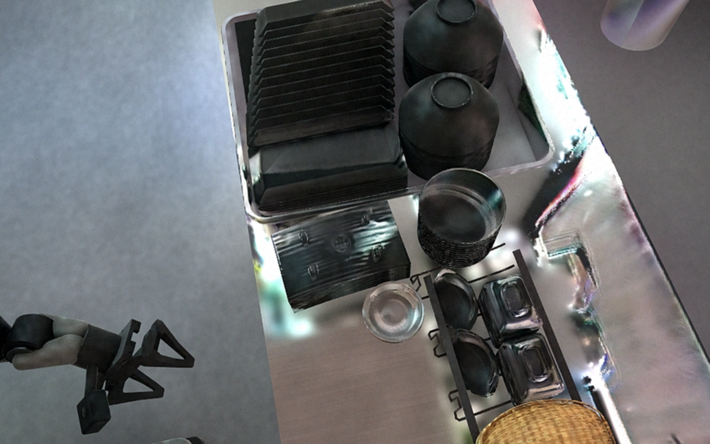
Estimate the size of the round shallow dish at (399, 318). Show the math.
True size ~ 10.2 cm
Endpoints: (362, 311), (424, 311)
Size in the image = 424 - 362 = 62 px
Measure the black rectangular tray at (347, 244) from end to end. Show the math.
True size ~ 21.0 cm
Endpoints: (279, 267), (398, 230)
Size in the image = sqrt((398 - 279)**2 + (267 - 230)**2) = 125 px
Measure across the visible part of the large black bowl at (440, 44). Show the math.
True size ~ 19.0 cm
Endpoints: (403, 36), (503, 36)
Size in the image = 503 - 403 = 100 px
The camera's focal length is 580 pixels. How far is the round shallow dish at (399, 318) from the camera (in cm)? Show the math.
Depth = focal length * true size / size in the image = 580 * 10.2 / 62 = 95.4 cm
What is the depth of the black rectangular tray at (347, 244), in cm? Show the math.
Depth = focal length * true size / size in the image = 580 * 21.0 / 125 = 97.4 cm
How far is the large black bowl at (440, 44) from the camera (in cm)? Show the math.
Depth = focal length * true size / size in the image = 580 * 19.0 / 100 = 110.2 cm
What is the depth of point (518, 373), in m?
0.857
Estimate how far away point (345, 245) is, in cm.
96.8
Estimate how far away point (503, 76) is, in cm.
119.6
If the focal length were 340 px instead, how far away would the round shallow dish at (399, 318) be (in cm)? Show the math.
Depth = focal length * true size / size in the image = 340 * 10.2 / 62 = 55.9 cm
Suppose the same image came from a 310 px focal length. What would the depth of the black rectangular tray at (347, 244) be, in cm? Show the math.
Depth = focal length * true size / size in the image = 310 * 21.0 / 125 = 52.1 cm
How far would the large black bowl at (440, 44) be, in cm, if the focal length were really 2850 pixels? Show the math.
Depth = focal length * true size / size in the image = 2850 * 19.0 / 100 = 541.5 cm
